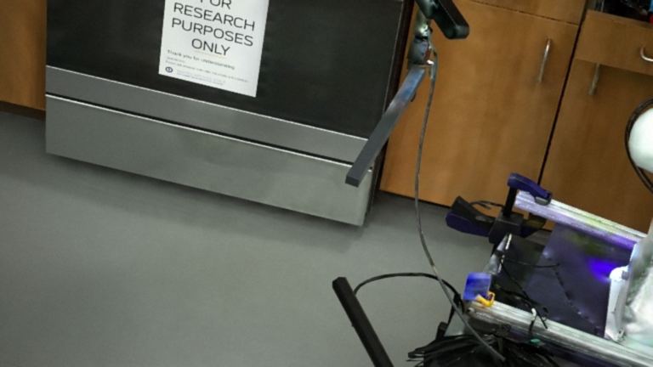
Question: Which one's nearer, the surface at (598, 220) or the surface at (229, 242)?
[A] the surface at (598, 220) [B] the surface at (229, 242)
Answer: A

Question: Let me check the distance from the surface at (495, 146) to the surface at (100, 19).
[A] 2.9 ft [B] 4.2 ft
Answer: A

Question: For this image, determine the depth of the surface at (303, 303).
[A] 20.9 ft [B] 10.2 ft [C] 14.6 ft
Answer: C

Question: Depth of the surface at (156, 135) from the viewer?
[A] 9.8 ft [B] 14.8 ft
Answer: B

